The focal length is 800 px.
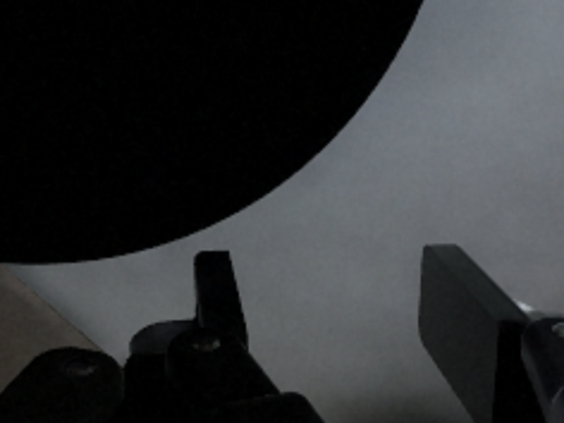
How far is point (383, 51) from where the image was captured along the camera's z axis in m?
0.181

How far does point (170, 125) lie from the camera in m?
0.211

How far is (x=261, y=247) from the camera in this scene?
27.1 cm

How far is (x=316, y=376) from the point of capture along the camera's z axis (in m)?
0.305

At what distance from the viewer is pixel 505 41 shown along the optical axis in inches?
9.70

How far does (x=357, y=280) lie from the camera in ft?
0.934

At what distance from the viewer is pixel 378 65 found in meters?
0.183

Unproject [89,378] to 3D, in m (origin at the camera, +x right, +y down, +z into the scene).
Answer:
(-0.027, 0.023, 0.109)

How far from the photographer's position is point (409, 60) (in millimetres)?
244

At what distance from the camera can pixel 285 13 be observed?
20.2 cm
